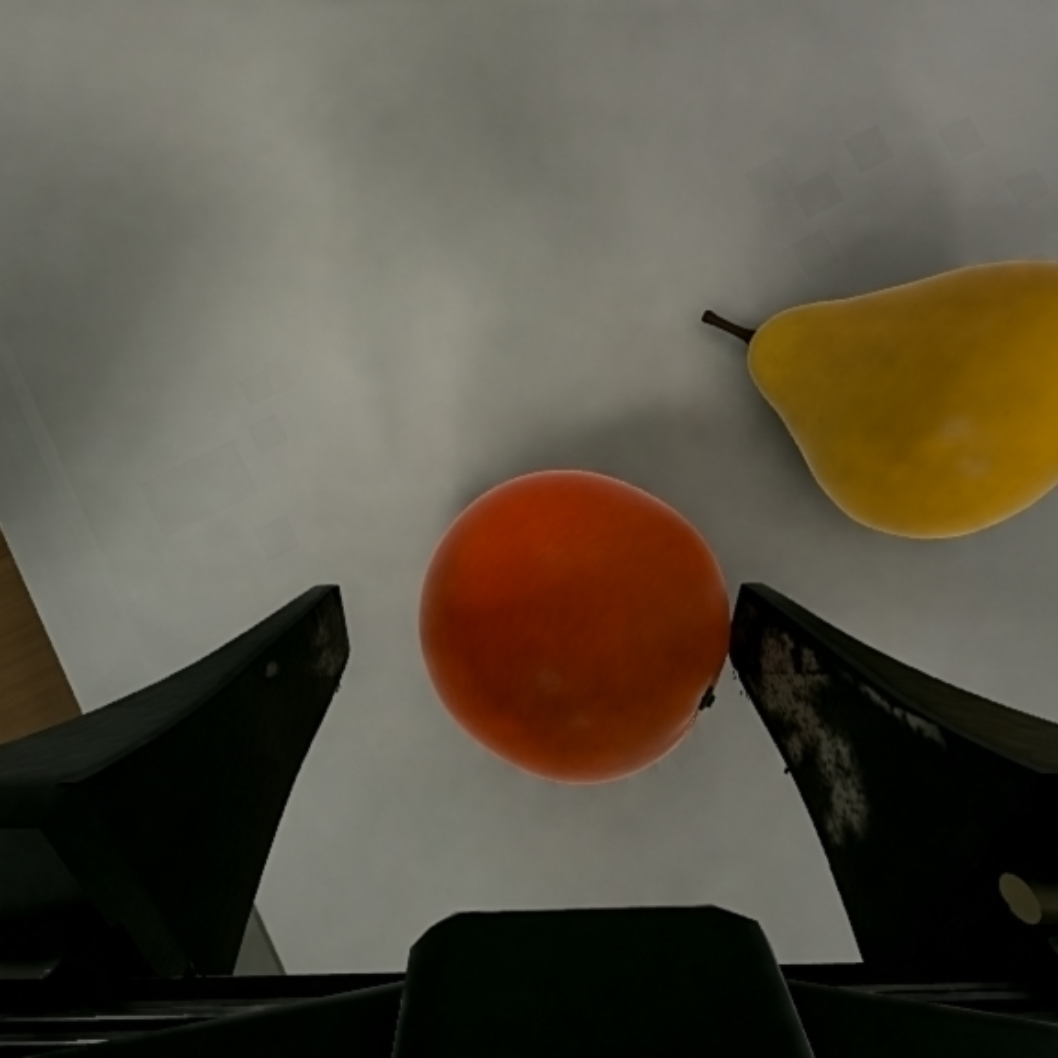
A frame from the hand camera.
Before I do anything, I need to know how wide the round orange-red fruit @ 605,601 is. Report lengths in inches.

2.6

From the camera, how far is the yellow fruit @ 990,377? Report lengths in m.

0.102

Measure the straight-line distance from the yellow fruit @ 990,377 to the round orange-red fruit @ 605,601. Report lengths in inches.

3.9

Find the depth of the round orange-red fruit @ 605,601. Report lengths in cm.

8.7

